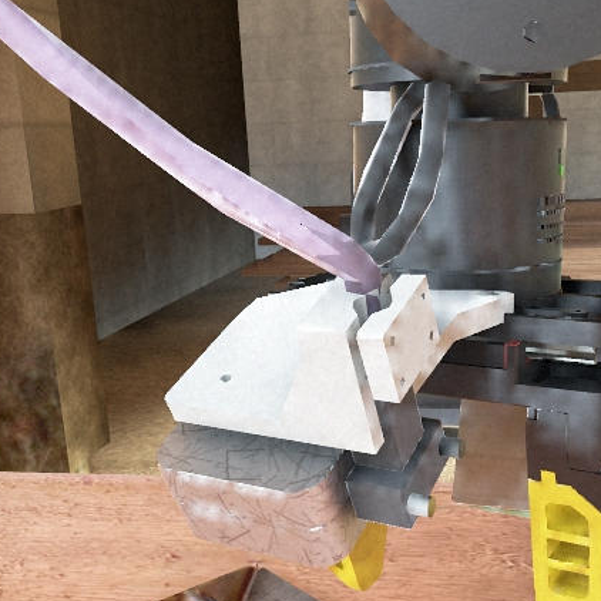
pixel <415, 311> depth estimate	15.8cm
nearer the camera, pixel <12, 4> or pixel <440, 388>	pixel <12, 4>
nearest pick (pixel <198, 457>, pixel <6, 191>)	pixel <198, 457>
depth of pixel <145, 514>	47.1cm
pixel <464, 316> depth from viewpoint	19.3cm
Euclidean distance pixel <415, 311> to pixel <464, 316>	3.8cm
